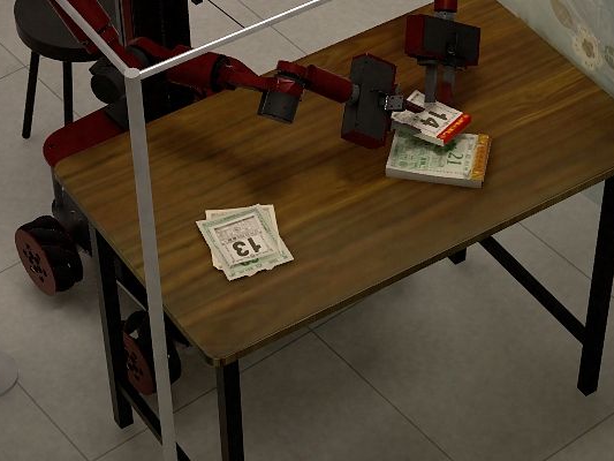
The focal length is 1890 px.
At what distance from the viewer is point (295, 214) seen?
11.345 feet

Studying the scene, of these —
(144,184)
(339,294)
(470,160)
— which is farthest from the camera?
(470,160)

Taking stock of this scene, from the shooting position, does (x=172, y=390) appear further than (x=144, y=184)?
Yes

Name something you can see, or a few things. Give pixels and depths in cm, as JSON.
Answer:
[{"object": "green printed paper", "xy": [209, 223], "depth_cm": 343.7}]

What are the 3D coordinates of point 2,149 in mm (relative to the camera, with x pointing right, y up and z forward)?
(-759, 203, 4700)

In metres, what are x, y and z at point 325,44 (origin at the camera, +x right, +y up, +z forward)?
(0.049, 0.491, 4.978)

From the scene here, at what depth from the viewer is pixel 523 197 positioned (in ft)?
11.43

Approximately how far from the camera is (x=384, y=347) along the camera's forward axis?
13.826ft

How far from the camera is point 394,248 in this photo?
3393 millimetres

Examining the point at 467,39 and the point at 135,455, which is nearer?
the point at 467,39

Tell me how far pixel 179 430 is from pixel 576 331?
2.881ft

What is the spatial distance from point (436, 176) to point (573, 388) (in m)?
0.83

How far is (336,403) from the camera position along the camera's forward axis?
13.448 ft

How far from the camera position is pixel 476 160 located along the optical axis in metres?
3.52

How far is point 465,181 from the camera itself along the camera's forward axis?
3.50 metres

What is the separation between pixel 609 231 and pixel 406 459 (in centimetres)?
66.6

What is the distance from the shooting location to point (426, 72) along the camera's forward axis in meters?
3.57

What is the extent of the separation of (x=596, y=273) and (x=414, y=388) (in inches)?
20.32
